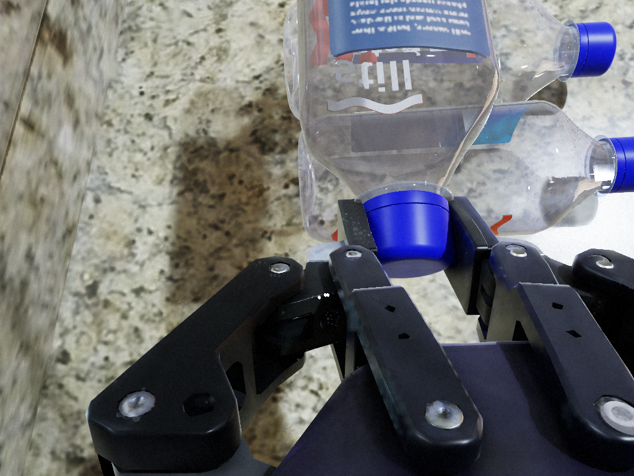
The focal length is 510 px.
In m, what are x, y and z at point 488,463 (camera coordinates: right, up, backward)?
(0.025, -0.033, -0.074)

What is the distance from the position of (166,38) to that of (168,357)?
1.003 ft

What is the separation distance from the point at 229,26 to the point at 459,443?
0.33 metres

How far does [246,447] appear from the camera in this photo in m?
0.08

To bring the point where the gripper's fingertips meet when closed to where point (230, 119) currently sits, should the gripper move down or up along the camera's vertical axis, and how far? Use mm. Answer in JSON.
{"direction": "up", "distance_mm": 72}

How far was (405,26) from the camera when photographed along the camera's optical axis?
0.15 metres

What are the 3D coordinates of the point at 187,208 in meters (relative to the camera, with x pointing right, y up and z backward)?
(-0.079, 0.018, -0.310)

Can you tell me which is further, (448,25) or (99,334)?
(99,334)

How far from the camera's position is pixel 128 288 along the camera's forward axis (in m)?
0.30

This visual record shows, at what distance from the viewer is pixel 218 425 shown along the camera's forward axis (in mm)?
77

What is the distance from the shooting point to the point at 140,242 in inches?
12.05

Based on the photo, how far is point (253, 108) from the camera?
32.5 centimetres

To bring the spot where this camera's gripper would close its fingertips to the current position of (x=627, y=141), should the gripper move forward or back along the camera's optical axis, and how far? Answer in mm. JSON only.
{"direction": "forward", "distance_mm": 87}

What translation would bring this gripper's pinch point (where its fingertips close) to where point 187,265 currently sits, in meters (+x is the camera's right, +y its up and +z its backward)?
(-0.105, -0.020, -0.129)

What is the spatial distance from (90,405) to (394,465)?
0.05m

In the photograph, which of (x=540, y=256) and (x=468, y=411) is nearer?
(x=468, y=411)

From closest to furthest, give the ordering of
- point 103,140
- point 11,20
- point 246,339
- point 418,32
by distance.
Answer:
point 246,339 < point 418,32 < point 11,20 < point 103,140

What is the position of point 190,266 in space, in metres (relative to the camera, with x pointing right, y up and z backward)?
(-0.075, -0.017, -0.300)

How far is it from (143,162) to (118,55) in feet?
0.27

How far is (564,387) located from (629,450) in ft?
0.04

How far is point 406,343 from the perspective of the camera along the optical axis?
8.7 centimetres

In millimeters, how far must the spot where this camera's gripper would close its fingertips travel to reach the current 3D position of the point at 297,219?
138

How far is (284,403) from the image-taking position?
27.7 centimetres

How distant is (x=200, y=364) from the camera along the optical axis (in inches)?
3.51

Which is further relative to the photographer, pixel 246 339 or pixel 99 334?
pixel 99 334

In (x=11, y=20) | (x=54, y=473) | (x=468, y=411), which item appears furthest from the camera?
(x=54, y=473)

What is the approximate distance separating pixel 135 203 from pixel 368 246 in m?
0.22
